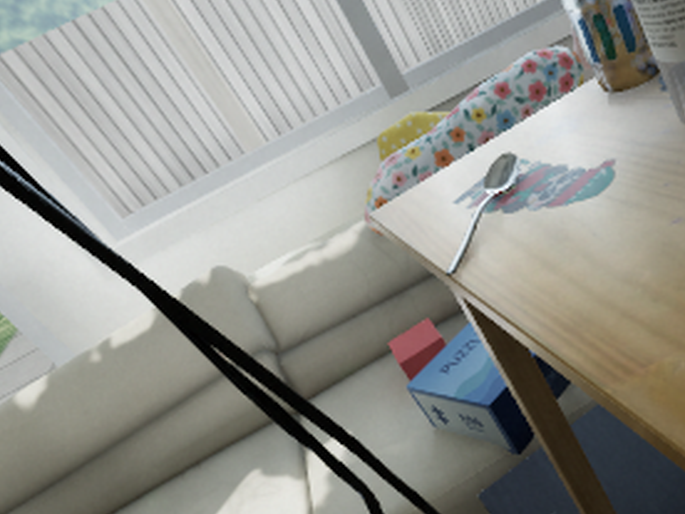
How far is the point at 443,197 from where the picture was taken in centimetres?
65.0

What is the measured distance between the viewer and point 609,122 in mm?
594

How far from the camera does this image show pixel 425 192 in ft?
2.255

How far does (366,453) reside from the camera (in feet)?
0.880

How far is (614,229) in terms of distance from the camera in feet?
1.399

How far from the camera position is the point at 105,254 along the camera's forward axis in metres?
0.221
